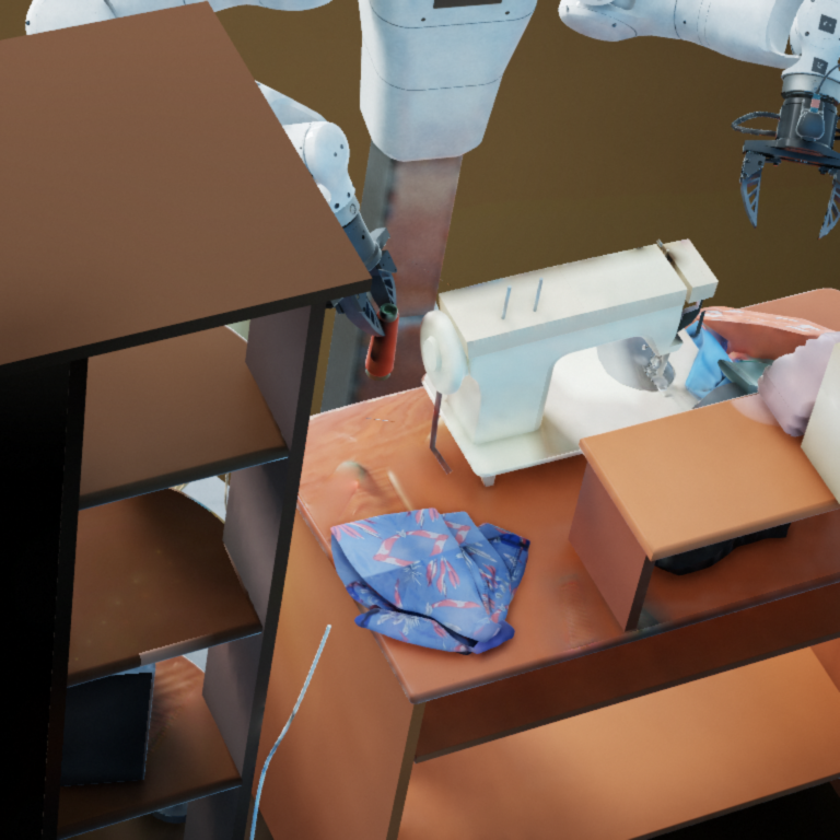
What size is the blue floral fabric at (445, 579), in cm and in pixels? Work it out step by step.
Actual span ~ 22.7 cm
Edge pixels: (333, 560), (516, 592)
Span in the image = sqrt((516 - 333)**2 + (592 - 560)**2) = 186 px
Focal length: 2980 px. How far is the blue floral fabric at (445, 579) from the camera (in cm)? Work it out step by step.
Depth = focal length * actual span / span in the image = 2980 * 22.7 / 186 = 363.7 cm
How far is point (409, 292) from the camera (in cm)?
405.0
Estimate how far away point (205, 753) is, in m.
3.529
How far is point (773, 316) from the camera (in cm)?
394.7
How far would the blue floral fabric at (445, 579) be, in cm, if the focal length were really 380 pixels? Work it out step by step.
Depth = focal length * actual span / span in the image = 380 * 22.7 / 186 = 46.4 cm
